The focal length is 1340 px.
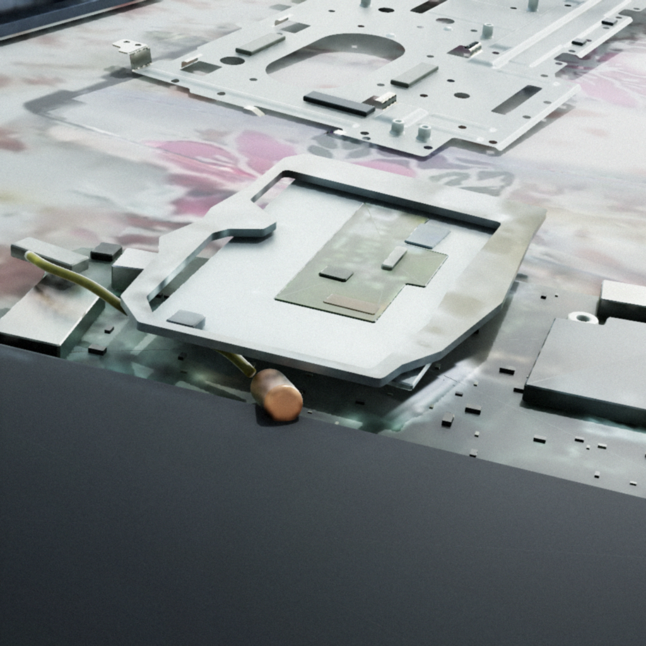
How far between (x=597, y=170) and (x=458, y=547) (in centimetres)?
22.3

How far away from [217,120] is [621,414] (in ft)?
0.664

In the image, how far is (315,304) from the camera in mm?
288

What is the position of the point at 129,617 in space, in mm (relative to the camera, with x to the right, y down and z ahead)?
(-29, 44, 199)

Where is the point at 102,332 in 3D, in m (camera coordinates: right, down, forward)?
(-0.047, 0.002, 0.286)

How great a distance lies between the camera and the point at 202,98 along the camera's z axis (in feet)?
1.471

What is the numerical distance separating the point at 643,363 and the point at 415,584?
0.097 meters

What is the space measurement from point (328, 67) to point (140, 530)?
304 mm

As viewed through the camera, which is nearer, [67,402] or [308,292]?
[67,402]

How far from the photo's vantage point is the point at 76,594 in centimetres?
20.3

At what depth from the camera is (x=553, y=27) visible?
531 mm

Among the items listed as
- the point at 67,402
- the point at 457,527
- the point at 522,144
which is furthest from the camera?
the point at 522,144

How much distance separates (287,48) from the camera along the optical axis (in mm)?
493

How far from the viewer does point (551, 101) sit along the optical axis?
0.460 metres

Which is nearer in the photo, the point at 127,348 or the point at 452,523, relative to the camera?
the point at 452,523

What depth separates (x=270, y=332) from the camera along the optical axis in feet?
0.904

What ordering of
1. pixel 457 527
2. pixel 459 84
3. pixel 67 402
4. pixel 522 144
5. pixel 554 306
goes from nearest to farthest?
pixel 457 527, pixel 67 402, pixel 554 306, pixel 522 144, pixel 459 84

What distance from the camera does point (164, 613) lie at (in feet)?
0.659

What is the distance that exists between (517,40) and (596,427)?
275 millimetres

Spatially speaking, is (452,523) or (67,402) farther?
(67,402)

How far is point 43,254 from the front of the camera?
0.295 meters

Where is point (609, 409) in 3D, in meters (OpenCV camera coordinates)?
(0.058, 0.017, 0.271)

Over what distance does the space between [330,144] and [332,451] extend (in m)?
0.191
